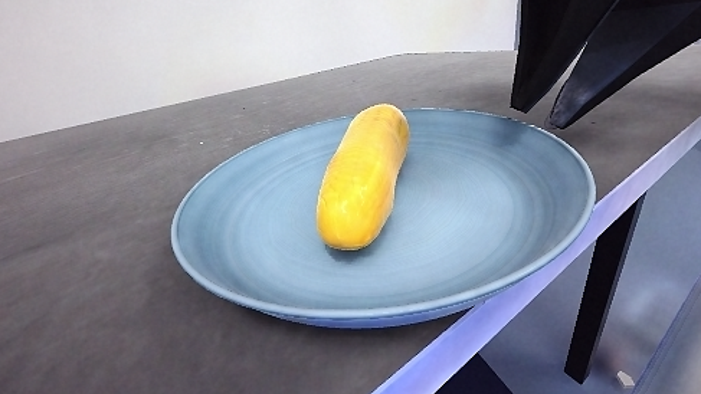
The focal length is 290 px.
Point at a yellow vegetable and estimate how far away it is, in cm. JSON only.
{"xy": [344, 210], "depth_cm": 10.9}
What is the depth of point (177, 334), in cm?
10.9
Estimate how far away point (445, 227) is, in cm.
13.5
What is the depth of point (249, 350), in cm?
9.9
